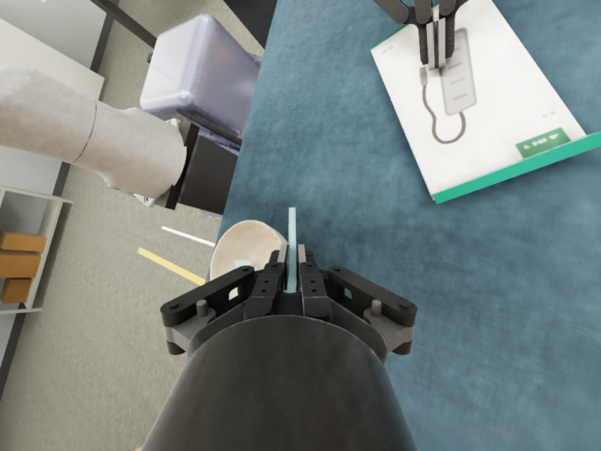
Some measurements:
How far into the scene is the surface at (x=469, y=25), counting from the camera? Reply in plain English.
Roughly 24.5 cm from the viewpoint.
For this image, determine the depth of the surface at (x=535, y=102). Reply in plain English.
Its depth is about 20.9 cm.
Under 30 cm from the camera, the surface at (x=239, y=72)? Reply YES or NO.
NO
